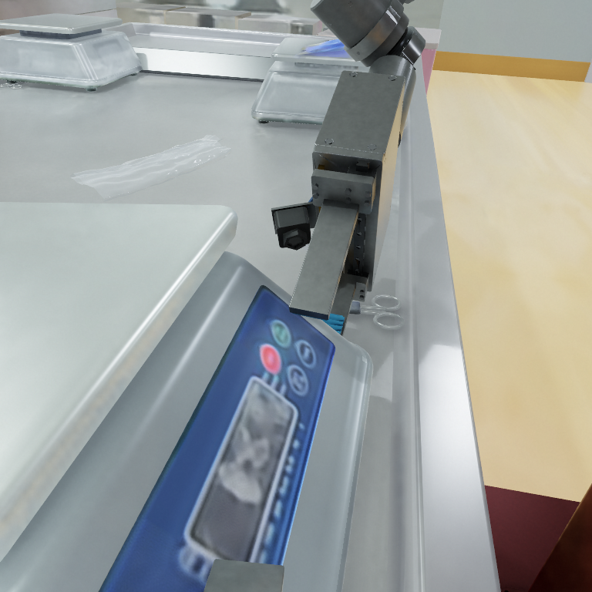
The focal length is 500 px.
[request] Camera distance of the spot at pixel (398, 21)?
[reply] 432 mm
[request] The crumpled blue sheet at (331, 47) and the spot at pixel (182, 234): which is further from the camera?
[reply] the crumpled blue sheet at (331, 47)
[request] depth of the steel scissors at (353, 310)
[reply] 453 mm
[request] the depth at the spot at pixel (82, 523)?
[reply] 159 mm
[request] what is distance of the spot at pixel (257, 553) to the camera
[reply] 192 mm
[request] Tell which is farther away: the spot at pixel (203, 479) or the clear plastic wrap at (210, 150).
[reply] the clear plastic wrap at (210, 150)
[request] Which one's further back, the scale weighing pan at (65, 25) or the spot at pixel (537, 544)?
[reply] the scale weighing pan at (65, 25)
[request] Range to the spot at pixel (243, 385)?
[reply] 238 mm
